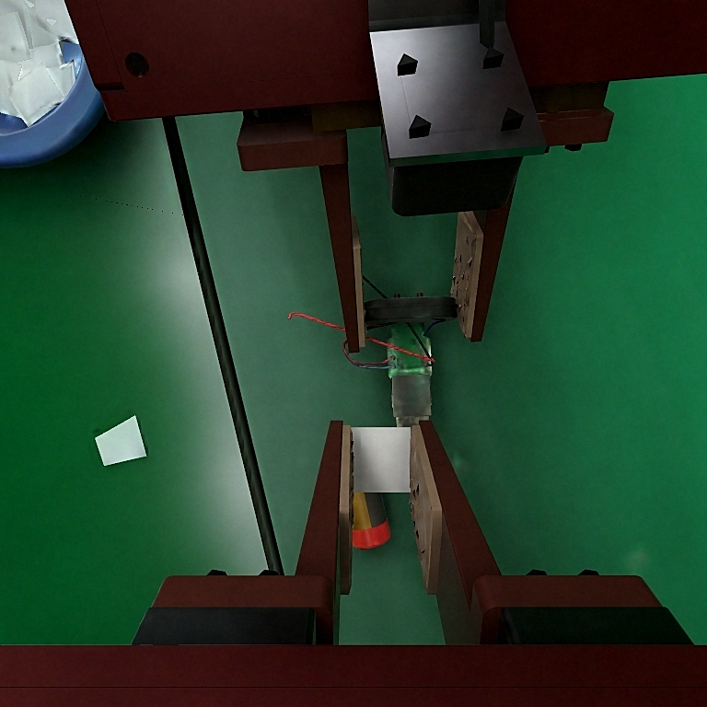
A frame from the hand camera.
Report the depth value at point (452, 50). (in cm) Roughly 9.9 centimetres from the viewpoint.
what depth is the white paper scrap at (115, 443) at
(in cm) It's roughly 21.3 centimetres from the lens.
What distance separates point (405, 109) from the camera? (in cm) 9.3 centimetres.
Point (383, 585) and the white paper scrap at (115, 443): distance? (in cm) roughly 12.5 centimetres
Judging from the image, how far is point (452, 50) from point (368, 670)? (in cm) About 10.4 centimetres.
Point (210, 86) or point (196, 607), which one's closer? Point (196, 607) is the nearer one.
